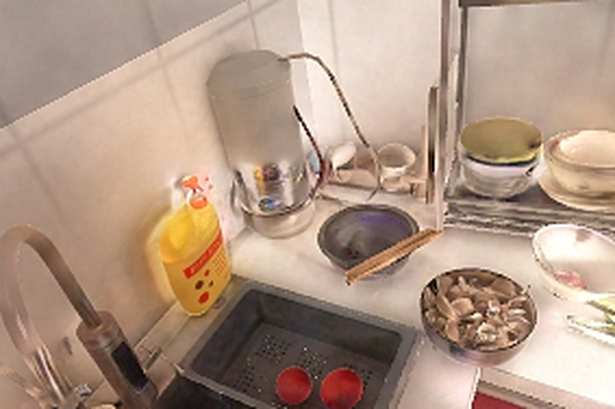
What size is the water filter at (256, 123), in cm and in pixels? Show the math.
Real size ≈ 41.4 cm
Edge pixels: (244, 52), (276, 234)
Size in pixels = √((276 − 244)² + (234 − 52)²) = 185 px
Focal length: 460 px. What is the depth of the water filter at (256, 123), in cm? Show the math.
Distance = focal length × real size / size in pixels = 460 × 41.4 / 185 = 102.9 cm
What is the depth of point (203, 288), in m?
0.922
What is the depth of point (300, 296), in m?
0.950
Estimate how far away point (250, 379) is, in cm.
91.0
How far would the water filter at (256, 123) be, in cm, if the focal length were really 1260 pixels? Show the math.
Distance = focal length × real size / size in pixels = 1260 × 41.4 / 185 = 282.0 cm
